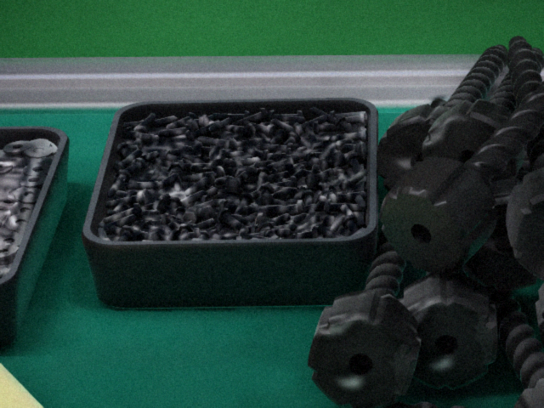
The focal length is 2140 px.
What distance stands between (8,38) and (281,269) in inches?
9.21

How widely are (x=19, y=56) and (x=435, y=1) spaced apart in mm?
152

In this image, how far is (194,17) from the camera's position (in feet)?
2.537

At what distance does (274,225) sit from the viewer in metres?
0.581

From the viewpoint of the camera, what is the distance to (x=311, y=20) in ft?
2.511

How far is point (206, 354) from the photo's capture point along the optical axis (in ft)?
1.805

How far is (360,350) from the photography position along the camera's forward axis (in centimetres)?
50.2

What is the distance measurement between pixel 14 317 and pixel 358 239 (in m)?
0.091

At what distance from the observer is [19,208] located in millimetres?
597

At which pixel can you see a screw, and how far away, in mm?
[235,223], 575 mm

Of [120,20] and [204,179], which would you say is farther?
[120,20]

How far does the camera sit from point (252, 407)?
52.6cm

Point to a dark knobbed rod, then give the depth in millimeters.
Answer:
(351, 342), 502 millimeters

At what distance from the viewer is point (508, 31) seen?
0.749 metres

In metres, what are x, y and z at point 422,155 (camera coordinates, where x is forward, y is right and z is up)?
(0.565, 0.040, 0.013)

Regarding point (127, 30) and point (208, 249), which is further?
point (127, 30)

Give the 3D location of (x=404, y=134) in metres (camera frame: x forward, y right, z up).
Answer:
(0.584, 0.036, 0.019)

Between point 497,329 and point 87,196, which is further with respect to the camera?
point 87,196

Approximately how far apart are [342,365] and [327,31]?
10.66 inches
